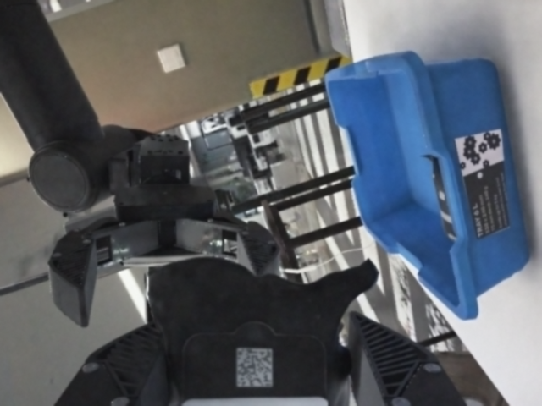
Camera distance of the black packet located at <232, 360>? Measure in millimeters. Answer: 168 mm
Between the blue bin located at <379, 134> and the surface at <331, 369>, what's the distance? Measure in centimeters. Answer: 52.4 cm
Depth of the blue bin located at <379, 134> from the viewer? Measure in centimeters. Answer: 65.5 cm
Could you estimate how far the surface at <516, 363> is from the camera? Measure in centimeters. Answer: 52.2 cm
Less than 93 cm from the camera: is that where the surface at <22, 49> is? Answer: yes
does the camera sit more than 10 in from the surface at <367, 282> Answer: no
